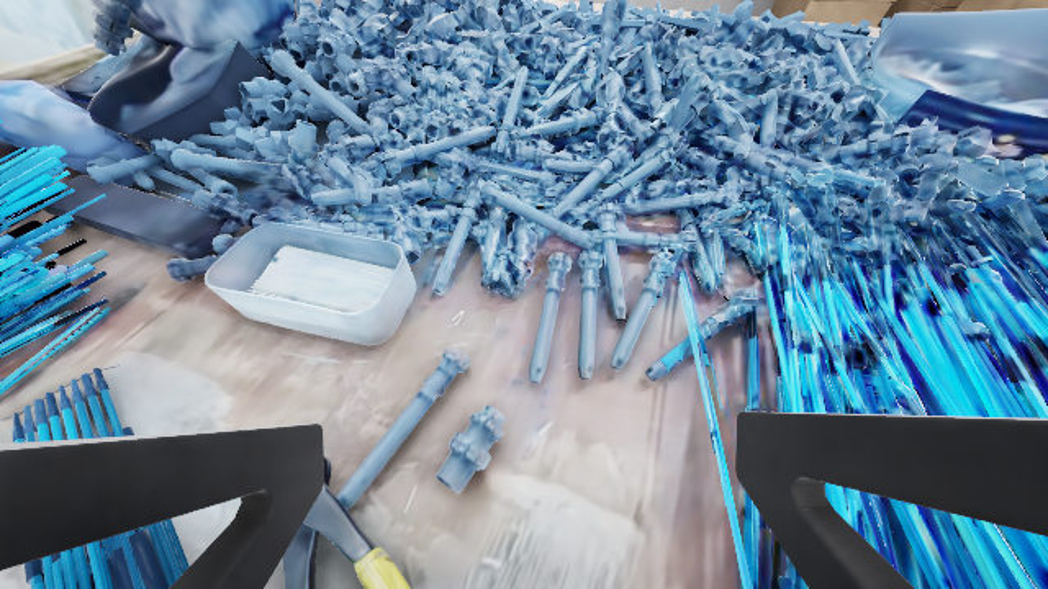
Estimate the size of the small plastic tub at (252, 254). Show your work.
Actual size ≈ 12.9 cm
Edge pixels: (216, 261), (412, 300)
Apparent size = sqrt((412 - 216)^2 + (300 - 261)^2) = 200 px
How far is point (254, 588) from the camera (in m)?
0.054
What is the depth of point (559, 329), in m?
0.229
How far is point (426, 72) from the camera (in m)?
0.313
